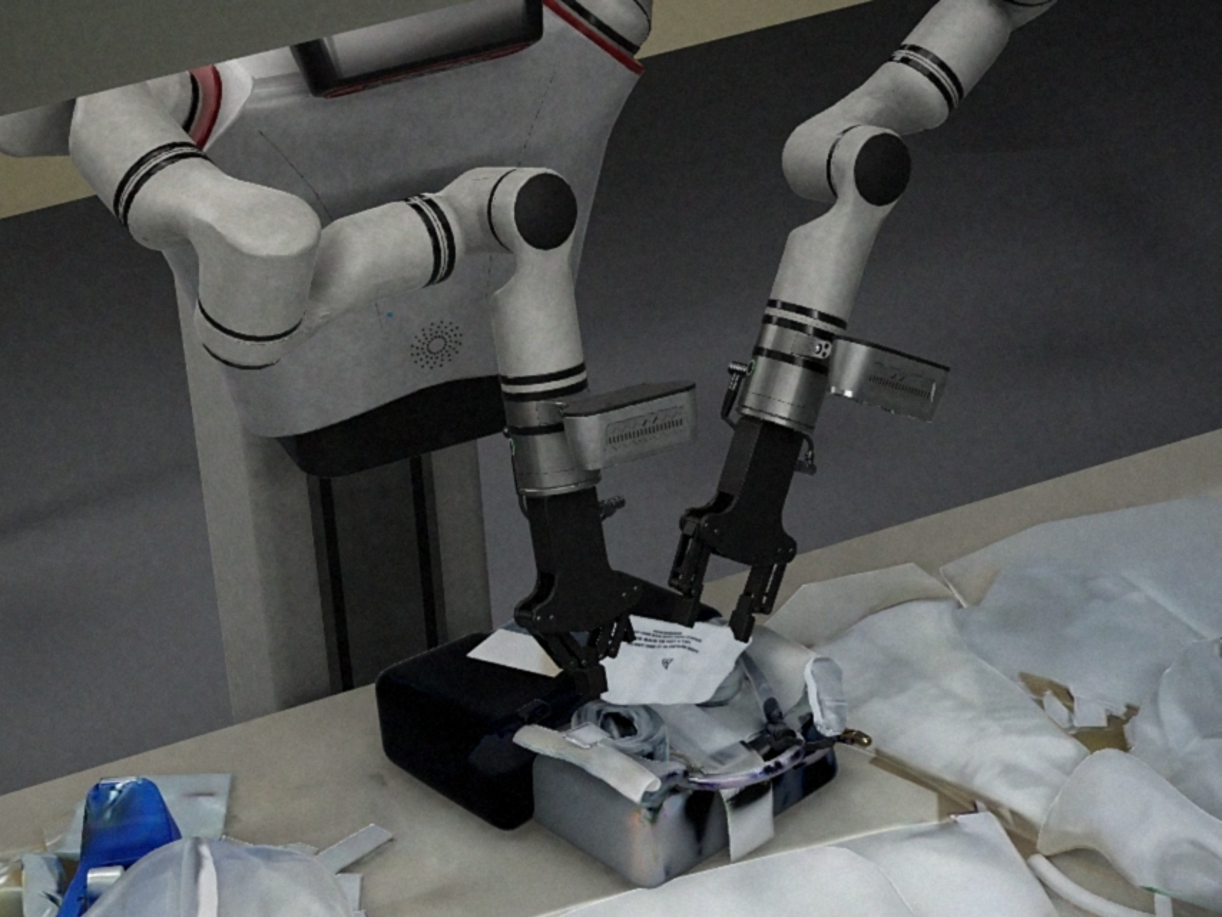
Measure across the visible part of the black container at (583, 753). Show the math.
Actual size ≈ 32.3 cm
Endpoints: (384, 750), (836, 758)
Apparent size = √((836 − 384)² + (758 − 750)²) = 452 px
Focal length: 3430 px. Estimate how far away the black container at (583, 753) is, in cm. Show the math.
Depth = focal length × actual size / apparent size = 3430 × 32.3 / 452 = 245.1 cm
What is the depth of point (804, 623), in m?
2.59
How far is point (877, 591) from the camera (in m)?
2.61
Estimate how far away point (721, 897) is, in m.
2.33
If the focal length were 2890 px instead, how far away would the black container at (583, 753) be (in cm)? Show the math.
Depth = focal length × actual size / apparent size = 2890 × 32.3 / 452 = 206.5 cm
